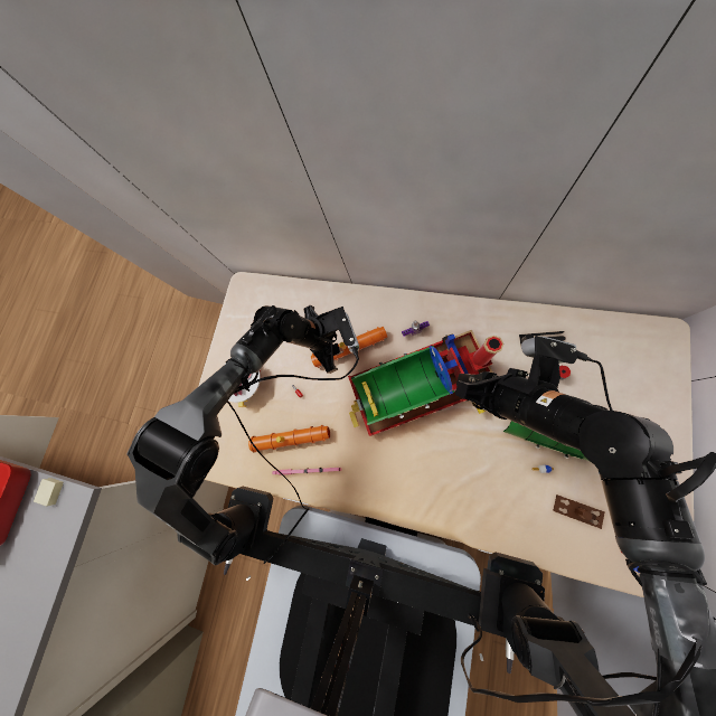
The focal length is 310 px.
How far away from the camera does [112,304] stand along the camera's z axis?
195.8 cm

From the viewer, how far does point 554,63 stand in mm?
309

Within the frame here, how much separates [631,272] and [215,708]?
218.6 cm

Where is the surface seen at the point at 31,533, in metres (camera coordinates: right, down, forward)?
(-0.926, 0.497, 0.877)

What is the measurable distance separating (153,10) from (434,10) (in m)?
0.299

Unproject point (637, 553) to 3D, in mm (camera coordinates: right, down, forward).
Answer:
(241, 169, 267)

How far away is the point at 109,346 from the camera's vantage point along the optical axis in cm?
188.9

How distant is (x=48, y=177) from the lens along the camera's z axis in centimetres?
87.7

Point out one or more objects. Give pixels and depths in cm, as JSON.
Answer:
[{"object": "orange ringed tube", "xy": [276, 441], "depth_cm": 75.1}, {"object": "green curved shell", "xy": [388, 388], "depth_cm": 73.5}, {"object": "small cream block", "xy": [47, 487], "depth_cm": 87.5}, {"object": "chimney", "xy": [496, 345], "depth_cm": 60.4}, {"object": "brown slotted plate", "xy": [583, 512], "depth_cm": 63.3}]

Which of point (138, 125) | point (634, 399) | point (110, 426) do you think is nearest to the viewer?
point (138, 125)

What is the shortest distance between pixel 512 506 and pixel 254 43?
89.3 centimetres

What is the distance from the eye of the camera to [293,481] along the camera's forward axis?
0.783 m

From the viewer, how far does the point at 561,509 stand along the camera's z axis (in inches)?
26.49

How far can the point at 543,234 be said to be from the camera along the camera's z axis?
0.548m

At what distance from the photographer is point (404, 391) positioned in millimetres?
727

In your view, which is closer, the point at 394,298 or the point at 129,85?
the point at 129,85

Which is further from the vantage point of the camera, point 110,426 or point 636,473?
point 110,426

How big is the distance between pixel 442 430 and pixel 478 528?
224 millimetres
